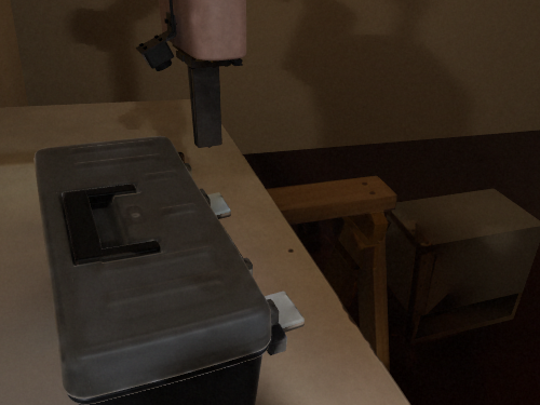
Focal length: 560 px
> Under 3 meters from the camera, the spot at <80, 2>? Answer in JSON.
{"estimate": true}
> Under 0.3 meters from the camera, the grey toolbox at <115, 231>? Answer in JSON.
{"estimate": false}
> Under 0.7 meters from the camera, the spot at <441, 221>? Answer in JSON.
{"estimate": false}
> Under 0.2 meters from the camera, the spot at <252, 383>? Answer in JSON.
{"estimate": false}
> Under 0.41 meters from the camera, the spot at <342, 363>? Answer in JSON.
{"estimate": false}
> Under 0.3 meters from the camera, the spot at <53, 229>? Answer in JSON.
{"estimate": false}
